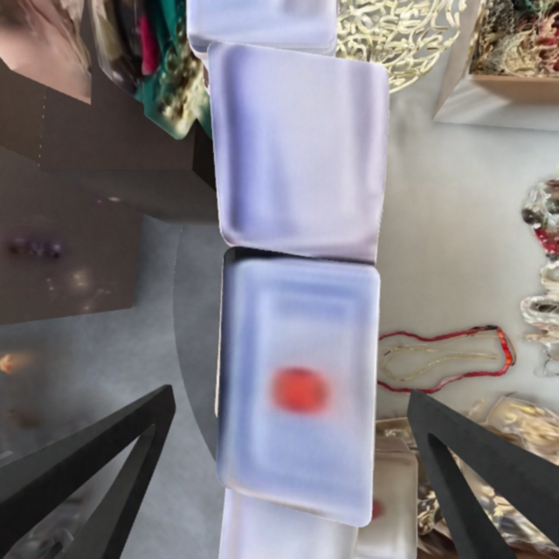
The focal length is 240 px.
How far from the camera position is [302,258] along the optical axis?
0.10m

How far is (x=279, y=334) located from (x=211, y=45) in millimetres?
141

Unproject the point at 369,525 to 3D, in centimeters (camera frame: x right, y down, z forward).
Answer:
(8.7, 23.9, 23.5)

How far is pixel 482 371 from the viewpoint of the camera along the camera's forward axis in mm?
317

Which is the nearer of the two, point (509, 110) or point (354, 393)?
point (354, 393)

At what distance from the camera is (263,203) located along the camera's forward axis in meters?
0.11

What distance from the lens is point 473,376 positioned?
315 millimetres

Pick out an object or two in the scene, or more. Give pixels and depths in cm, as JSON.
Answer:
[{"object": "pale yellow openwork bowl", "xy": [434, 45], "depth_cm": 29.3}, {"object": "translucent box", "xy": [300, 377], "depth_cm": 10.1}]

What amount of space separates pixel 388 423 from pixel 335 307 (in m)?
0.31

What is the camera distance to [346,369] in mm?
99

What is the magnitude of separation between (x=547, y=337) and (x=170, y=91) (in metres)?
0.73

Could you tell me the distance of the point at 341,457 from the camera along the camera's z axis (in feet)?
0.32

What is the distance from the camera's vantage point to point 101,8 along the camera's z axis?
0.38 meters

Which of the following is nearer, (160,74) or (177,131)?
(160,74)

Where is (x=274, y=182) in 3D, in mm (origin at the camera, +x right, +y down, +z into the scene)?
(-2, -44, 110)

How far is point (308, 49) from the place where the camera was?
0.12 m

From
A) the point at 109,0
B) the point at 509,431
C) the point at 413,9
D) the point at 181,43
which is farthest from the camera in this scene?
the point at 181,43

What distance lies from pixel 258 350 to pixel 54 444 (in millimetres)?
64
